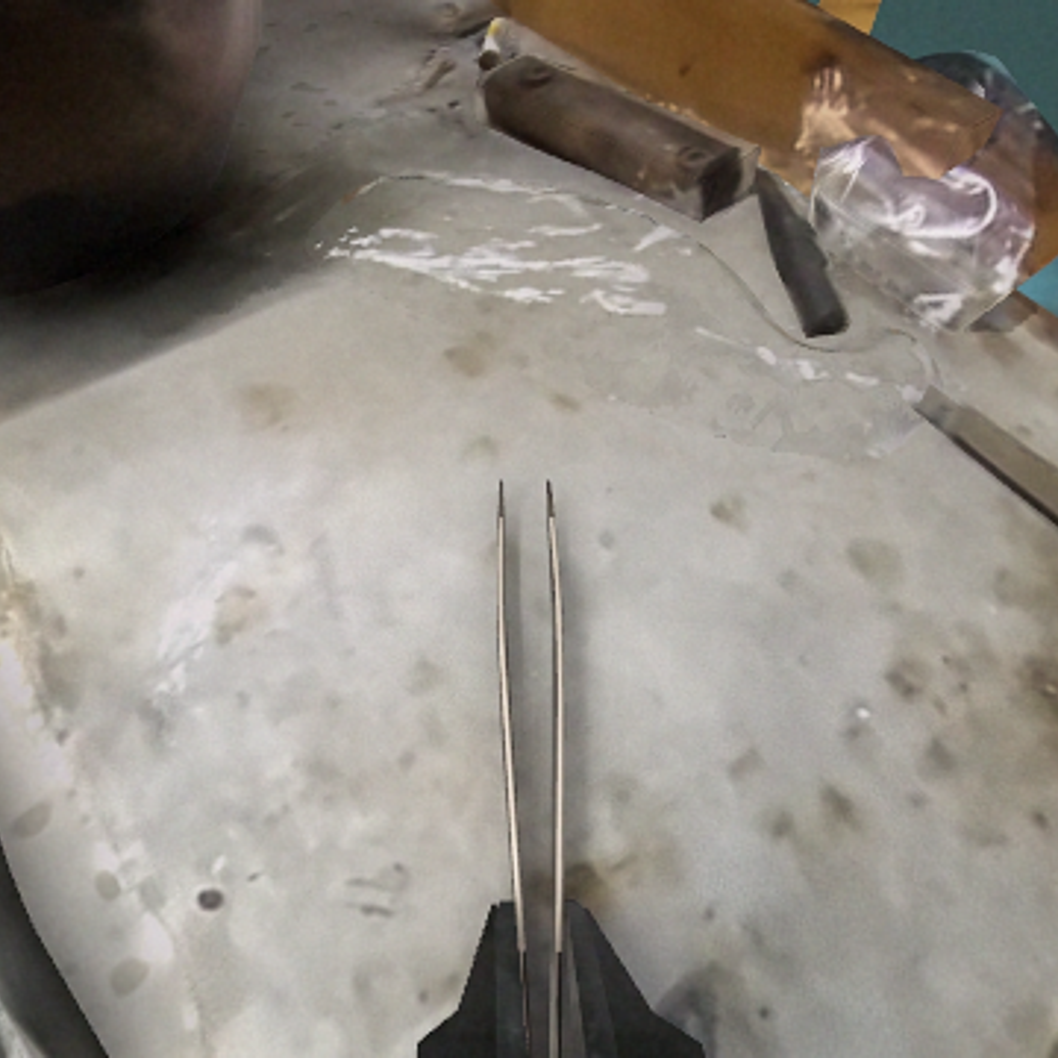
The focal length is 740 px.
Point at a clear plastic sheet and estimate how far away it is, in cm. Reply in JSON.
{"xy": [724, 371], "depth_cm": 20.4}
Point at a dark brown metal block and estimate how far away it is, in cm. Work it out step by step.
Pixel: (565, 104)
Edge pixels: (476, 83), (746, 190)
Size in pixels = √((746 - 476)² + (190 - 83)²) = 290 px
Physical size ≈ 10.7 cm
Distance from the camera = focal length × physical size / size in pixels = 740 × 10.7 / 290 = 27.3 cm
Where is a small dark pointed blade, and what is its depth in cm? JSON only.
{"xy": [777, 204], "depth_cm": 24.7}
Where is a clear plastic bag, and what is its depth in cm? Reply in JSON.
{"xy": [1027, 195], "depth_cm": 21.7}
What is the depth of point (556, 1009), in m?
0.118
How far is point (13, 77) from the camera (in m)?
0.159
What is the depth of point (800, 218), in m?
0.243
